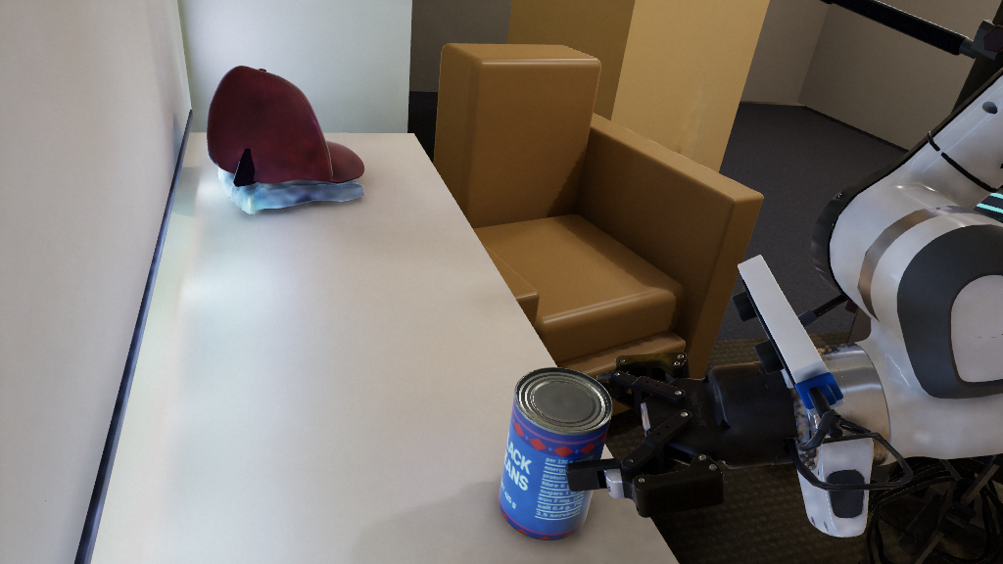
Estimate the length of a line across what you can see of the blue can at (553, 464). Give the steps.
Actual size ≈ 13.3 cm
Edges: (543, 540), (568, 369)
Size in pixels = √((568 - 543)² + (540 - 369)²) = 173 px
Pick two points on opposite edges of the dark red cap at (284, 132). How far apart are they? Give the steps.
Actual size ≈ 14.6 cm
Edges: (283, 78), (286, 180)
Size in pixels = √((286 - 283)² + (180 - 78)²) = 102 px
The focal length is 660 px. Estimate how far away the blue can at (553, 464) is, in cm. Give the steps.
Distance from the camera = focal length · actual size / size in pixels = 660 · 13.3 / 173 = 50.7 cm
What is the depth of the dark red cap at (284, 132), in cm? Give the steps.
Distance from the camera = focal length · actual size / size in pixels = 660 · 14.6 / 102 = 94.5 cm
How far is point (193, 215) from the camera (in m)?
0.923
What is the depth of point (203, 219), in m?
0.916
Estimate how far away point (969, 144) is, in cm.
47.7
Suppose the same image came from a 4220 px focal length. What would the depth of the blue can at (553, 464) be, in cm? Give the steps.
Distance from the camera = focal length · actual size / size in pixels = 4220 · 13.3 / 173 = 324.4 cm
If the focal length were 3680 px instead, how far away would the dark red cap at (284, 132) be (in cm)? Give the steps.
Distance from the camera = focal length · actual size / size in pixels = 3680 · 14.6 / 102 = 526.7 cm
